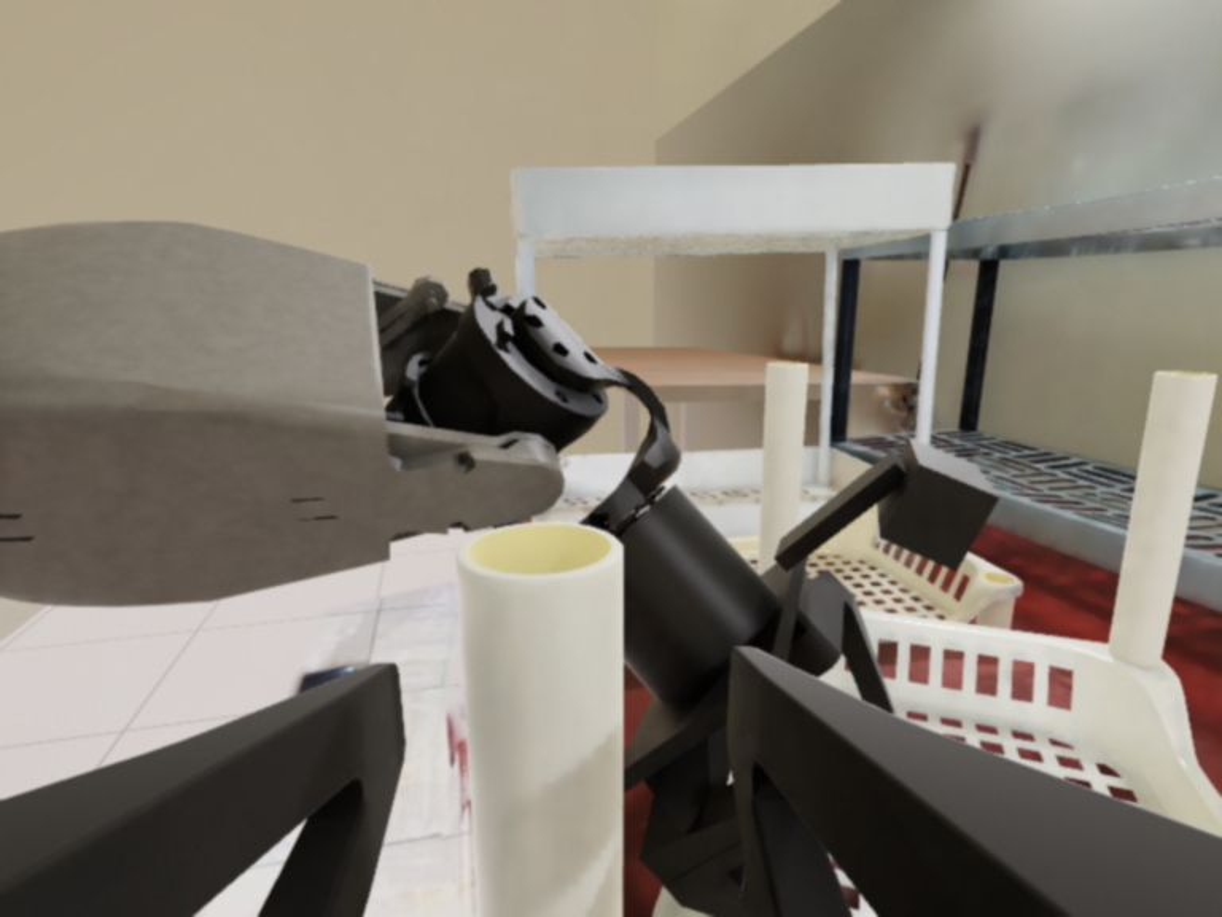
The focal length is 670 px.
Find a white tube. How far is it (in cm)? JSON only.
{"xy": [543, 749], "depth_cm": 7.5}
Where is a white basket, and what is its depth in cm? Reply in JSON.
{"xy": [1151, 744], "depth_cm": 28.4}
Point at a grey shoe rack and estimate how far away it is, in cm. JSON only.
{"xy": [1089, 228], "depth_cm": 46.9}
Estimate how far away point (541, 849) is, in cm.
7.8
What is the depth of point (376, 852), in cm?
7.9
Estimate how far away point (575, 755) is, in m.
0.076
